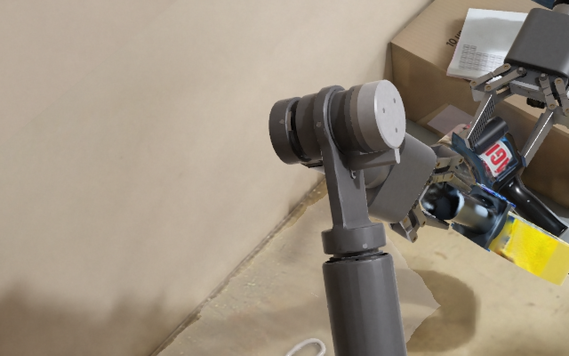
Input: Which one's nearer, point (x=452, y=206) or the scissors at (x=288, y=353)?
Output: The nearer one is point (x=452, y=206).
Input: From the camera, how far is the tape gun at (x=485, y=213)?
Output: Close to 46.0 in.
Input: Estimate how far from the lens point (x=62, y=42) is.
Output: 40.5 in or so.
